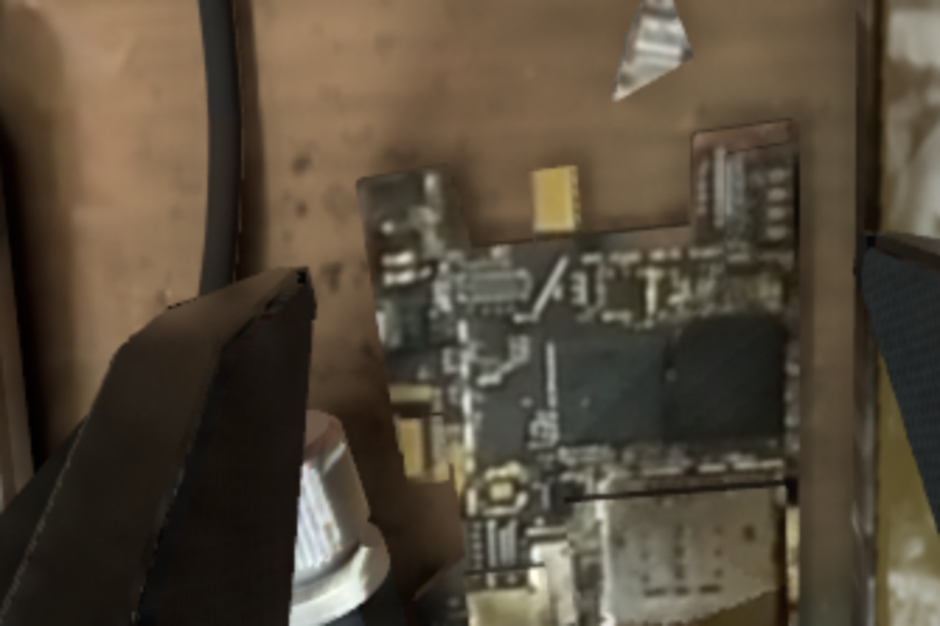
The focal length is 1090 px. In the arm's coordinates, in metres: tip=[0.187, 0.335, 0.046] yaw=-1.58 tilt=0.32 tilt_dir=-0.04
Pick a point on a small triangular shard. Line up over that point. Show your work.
Small triangular shard: at (669, 40)
Where the gripper would land: (575, 245)
Gap right in the picture ≈ 0.011 m
Gap up in the picture ≈ 0.021 m
Picture right, in the arm's axes = (cos(yaw), sin(yaw)) = (cos(-1.58), sin(-1.58)) = (-0.009, -1.000)
Picture up, in the arm's axes = (-sin(yaw), cos(yaw)) = (1.000, -0.009)
Move = gap right · picture right + gap up · picture up = 0.011 · (-0.009, -1.000) + 0.021 · (1.000, -0.009) = (0.021, -0.011) m
Target = tip + move = (0.187, 0.335) + (0.021, -0.011) = (0.208, 0.324) m
Distance to move = √(0.021² + (-0.011)²) = 0.024 m
Already lined up (within 0.02 m)? 0.024 ≥ 0.02, so no
